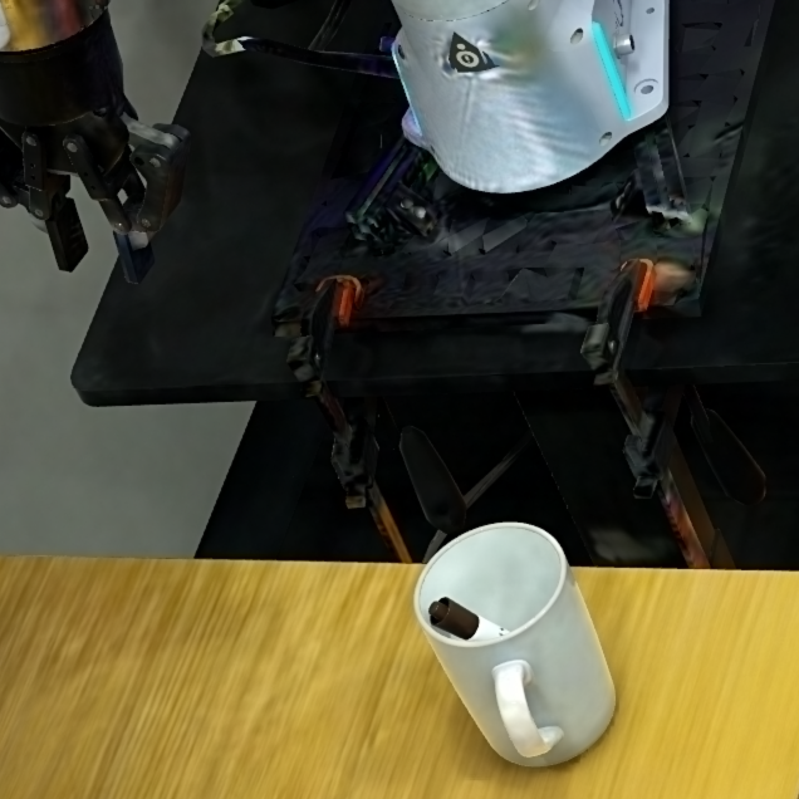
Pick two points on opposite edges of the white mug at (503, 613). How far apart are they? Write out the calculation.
Actual size ~ 14.3 cm
Edges: (464, 534), (575, 756)
Size in pixels = sqrt((575 - 464)**2 + (756 - 534)**2) = 248 px
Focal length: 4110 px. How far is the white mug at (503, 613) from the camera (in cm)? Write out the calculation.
Depth = focal length * actual size / size in pixels = 4110 * 14.3 / 248 = 237.0 cm
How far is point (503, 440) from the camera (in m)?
3.713
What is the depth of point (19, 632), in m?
2.567
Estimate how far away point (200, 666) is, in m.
2.503
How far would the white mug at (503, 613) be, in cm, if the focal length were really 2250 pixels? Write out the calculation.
Depth = focal length * actual size / size in pixels = 2250 * 14.3 / 248 = 129.7 cm
